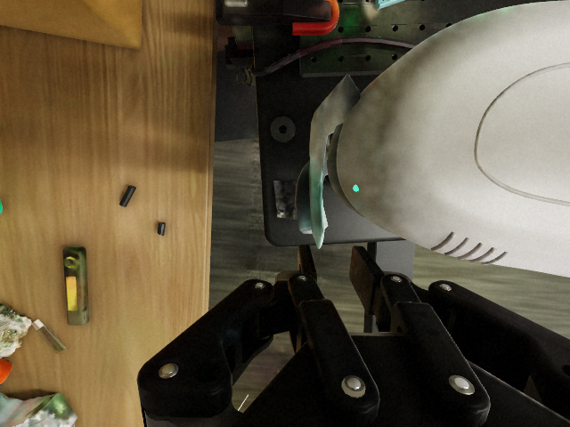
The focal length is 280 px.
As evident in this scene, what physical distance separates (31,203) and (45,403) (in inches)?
10.97

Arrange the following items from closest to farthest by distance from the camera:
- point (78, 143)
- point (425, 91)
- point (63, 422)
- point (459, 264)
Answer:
point (425, 91), point (78, 143), point (63, 422), point (459, 264)

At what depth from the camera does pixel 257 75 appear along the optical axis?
273 mm

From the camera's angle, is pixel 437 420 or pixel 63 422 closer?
pixel 437 420

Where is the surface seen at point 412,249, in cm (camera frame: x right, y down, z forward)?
(15.3, 4.3, 33.9)

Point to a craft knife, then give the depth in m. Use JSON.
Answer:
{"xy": [75, 315], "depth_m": 0.381}

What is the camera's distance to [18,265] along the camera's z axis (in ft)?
1.247

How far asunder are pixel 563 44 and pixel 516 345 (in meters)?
0.100

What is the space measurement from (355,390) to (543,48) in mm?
120

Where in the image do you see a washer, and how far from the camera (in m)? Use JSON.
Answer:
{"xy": [274, 124], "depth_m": 0.280}

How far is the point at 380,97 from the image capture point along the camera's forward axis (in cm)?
10.1

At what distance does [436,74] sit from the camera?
3.64 inches

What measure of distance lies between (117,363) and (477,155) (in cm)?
50.1

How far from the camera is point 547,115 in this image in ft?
0.299

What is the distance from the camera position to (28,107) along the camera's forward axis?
0.348 metres

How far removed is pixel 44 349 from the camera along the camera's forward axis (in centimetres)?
40.1

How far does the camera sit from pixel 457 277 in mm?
1168

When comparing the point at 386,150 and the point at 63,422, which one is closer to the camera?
the point at 386,150

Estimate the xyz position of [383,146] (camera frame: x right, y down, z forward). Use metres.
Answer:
(0.034, -0.023, 0.097)

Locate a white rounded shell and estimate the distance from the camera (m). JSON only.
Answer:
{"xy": [484, 102], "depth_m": 0.091}
